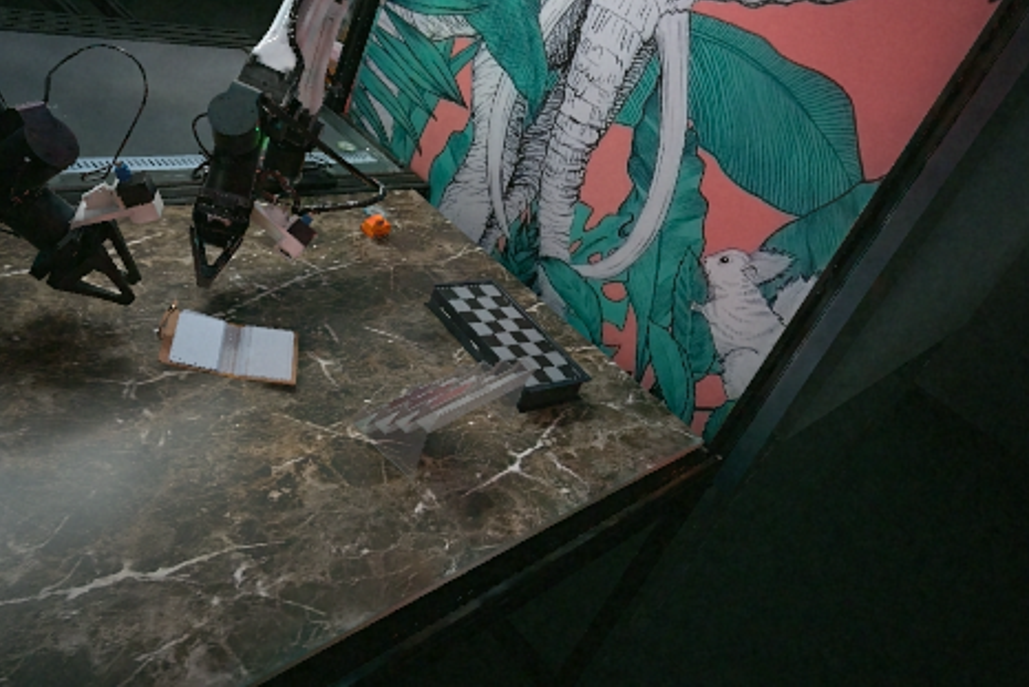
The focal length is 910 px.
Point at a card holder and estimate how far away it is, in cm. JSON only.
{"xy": [182, 336], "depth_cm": 106.6}
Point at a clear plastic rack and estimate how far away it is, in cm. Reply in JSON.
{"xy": [396, 429], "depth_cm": 103.2}
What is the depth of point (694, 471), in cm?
130.9
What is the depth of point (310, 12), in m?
1.177
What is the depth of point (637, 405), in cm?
136.3
